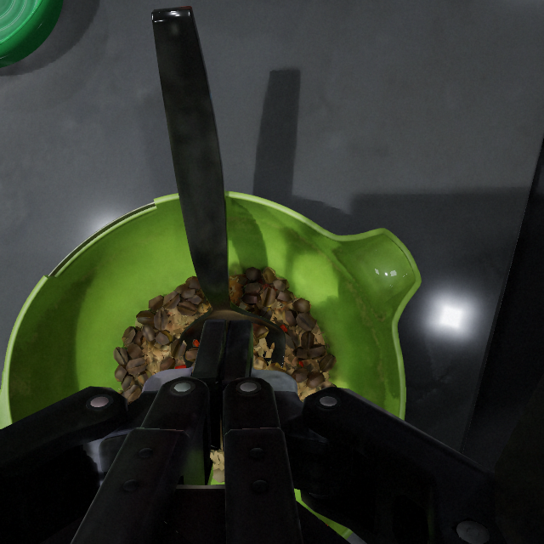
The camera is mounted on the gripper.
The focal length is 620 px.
which direction should the robot hand go, and how much, to face the black ladle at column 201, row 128 straight on
Answer in centimeters. Answer: Left: 1.7 centimeters, then up: 5.2 centimeters
how should the end effector move to reach point column 48, row 380, relative to itself
Answer in centimeters. Answer: Left: 10.4 centimeters, then down: 7.9 centimeters, then forward: 11.3 centimeters
How far left or right of the fingertips is point column 340, row 162, in centimeters? Answer: Right: 5.5 centimeters
In the direction the gripper is pointing, how far off is the black ladle, in centimeters? Answer: 10.4 centimeters
how much further forward from fingertips to point column 340, row 162
Answer in centimeters. Answer: 20.7 centimeters
How far should the end effector advance along its axis to be level with point column 232, row 207, in centimeters? Answer: 13.4 centimeters
Sighting down the gripper, is point column 232, row 207 within 2.4 centimeters of that line? Answer: Yes
